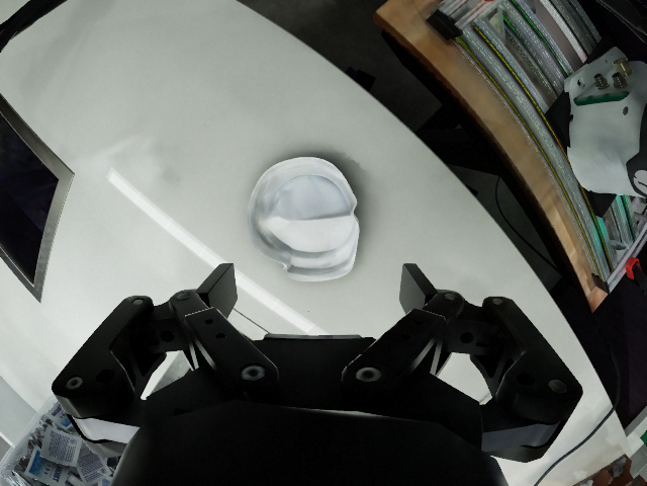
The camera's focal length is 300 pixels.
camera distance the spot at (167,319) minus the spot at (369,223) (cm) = -12.8
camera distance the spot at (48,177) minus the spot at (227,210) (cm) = 27.3
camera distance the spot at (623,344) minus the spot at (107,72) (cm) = 53.0
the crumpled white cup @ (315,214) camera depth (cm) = 20.5
